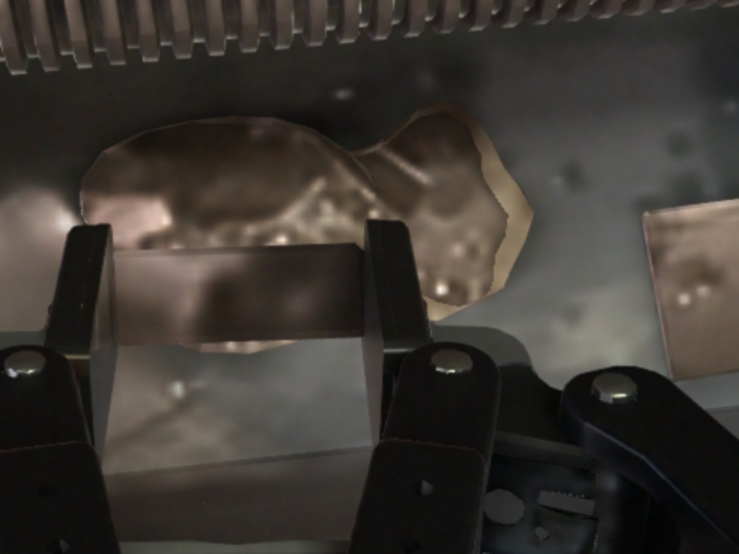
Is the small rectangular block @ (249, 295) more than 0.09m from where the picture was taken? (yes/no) yes
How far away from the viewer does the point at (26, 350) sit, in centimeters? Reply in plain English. The point at (26, 350) is at a depth of 17.3cm.
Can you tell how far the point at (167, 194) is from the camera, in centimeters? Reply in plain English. The point at (167, 194) sits 41.2cm from the camera.
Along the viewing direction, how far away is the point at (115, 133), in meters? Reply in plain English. The z-distance from the camera to the point at (115, 133) is 0.421m.
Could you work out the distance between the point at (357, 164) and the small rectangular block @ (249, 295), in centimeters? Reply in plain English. Taking depth into account, the point at (357, 164) and the small rectangular block @ (249, 295) are 21.5cm apart.
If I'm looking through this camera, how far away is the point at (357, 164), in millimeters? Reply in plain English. In this image, the depth of the point at (357, 164) is roughly 424mm.
